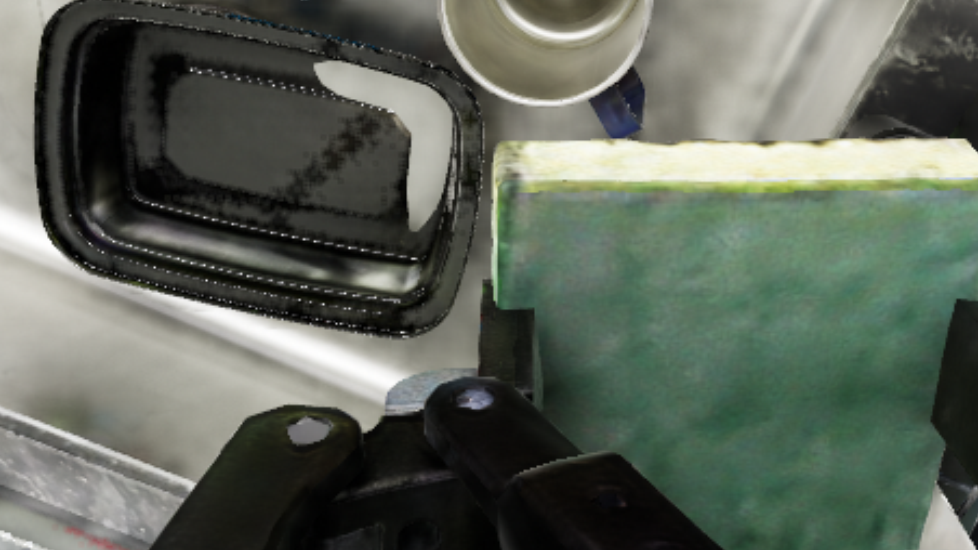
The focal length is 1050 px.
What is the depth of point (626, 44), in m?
0.462
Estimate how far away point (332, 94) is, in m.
0.566
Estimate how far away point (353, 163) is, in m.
0.579
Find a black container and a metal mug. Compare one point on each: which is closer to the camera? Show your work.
Black container: at (169, 198), depth: about 59.9 cm
Metal mug: at (559, 11), depth: about 51.6 cm
Depths: 51.6 < 59.9
Closer: metal mug
